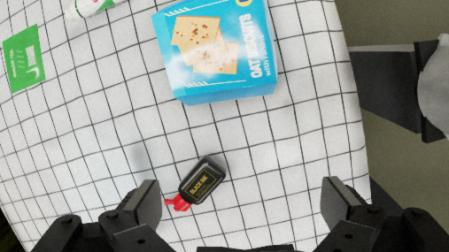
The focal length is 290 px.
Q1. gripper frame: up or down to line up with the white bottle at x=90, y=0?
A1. Up

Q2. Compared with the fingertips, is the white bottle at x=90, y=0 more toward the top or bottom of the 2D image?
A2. Top

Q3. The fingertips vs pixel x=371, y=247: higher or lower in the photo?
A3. Higher

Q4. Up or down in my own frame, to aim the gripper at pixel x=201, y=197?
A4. Down

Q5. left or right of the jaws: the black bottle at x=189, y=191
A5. Left

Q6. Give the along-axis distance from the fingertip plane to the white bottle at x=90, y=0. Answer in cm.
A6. 23 cm

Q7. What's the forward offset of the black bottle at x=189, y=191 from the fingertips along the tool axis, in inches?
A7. 10 in

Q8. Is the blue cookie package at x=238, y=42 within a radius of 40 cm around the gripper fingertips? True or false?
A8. True

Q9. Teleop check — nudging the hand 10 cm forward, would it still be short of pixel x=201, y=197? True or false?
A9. True

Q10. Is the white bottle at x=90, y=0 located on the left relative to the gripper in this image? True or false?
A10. True

